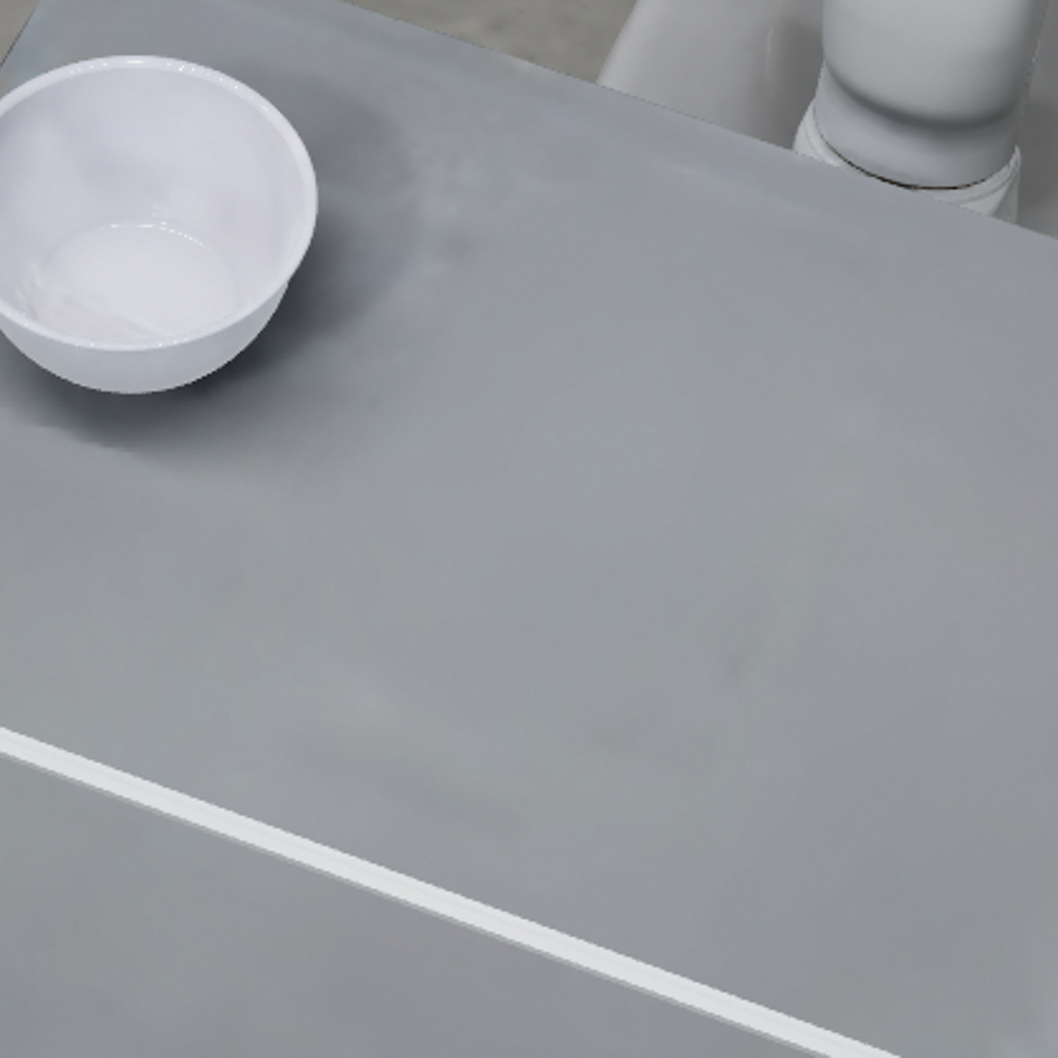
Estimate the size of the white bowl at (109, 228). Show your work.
Real size ~ 12.6 cm
Edge pixels: (7, 336), (253, 90)
Size in the image = sqrt((253 - 7)**2 + (336 - 90)**2) = 348 px
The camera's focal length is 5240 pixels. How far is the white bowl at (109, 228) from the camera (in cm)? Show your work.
Distance from the camera = focal length * real size / size in the image = 5240 * 12.6 / 348 = 189.7 cm
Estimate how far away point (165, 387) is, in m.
1.806
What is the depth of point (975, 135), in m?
1.964
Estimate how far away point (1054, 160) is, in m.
2.561
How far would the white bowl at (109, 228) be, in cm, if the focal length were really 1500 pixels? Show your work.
Distance from the camera = focal length * real size / size in the image = 1500 * 12.6 / 348 = 54.3 cm
